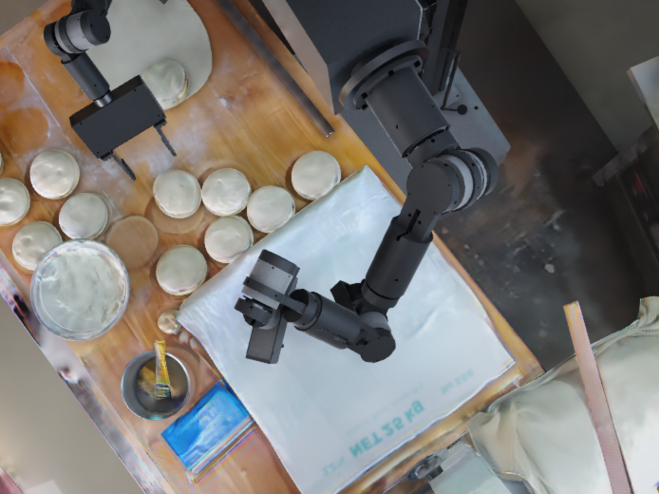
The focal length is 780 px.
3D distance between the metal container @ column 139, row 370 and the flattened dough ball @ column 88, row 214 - 34 cm
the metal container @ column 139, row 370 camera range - 159 cm
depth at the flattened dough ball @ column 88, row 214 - 162 cm
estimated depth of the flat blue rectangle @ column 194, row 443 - 157 cm
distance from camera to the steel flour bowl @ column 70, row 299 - 160 cm
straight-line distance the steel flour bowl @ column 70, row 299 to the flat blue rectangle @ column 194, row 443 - 39 cm
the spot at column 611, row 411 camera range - 144 cm
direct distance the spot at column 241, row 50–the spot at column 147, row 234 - 44 cm
